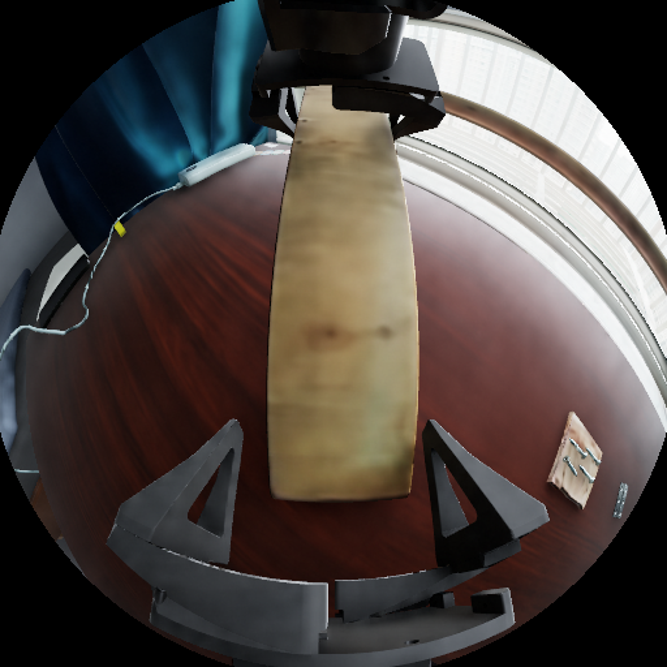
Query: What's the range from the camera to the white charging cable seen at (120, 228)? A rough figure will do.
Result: Roughly 0.27 m
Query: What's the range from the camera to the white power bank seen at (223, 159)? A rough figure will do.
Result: Roughly 0.33 m
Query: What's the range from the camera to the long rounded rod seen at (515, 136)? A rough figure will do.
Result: Roughly 0.16 m
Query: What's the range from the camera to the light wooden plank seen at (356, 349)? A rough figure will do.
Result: Roughly 0.12 m
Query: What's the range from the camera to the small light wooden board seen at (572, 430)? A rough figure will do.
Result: Roughly 0.13 m
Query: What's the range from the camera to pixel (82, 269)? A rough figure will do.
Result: Roughly 0.23 m
